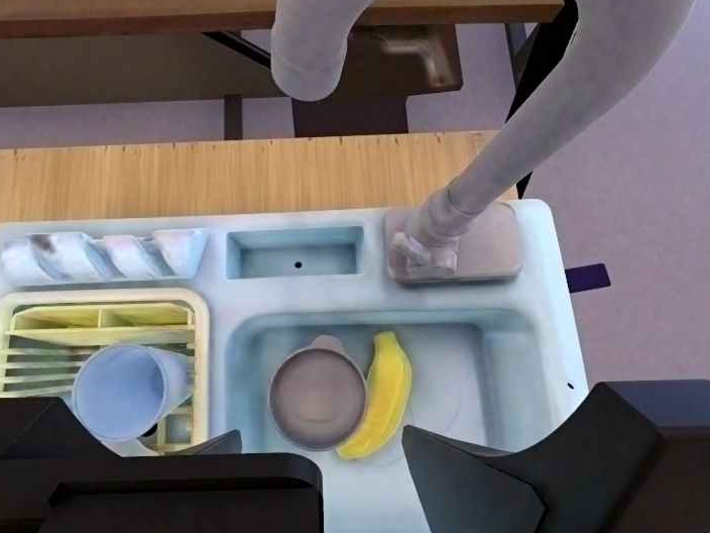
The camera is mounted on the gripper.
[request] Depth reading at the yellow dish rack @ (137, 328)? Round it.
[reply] Around 21 centimeters.
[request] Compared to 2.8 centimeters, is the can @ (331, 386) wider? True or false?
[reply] True.
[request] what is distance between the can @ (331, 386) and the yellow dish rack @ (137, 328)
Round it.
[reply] Around 13 centimeters.
